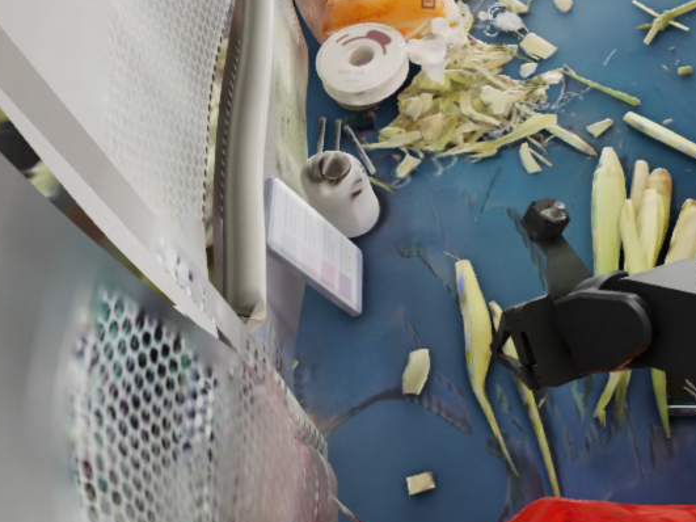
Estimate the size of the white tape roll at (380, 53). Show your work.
Actual size ~ 11.4 cm
Opposite edges: (316, 64), (408, 64)
Apparent size = 408 - 316 = 92 px
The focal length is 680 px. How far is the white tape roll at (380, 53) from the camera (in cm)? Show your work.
Depth = focal length * actual size / apparent size = 680 * 11.4 / 92 = 84.3 cm
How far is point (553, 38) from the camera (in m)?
0.862
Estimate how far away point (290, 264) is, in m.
0.612
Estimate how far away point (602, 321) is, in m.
0.456
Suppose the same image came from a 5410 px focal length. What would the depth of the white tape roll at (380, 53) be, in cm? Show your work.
Depth = focal length * actual size / apparent size = 5410 * 11.4 / 92 = 670.4 cm
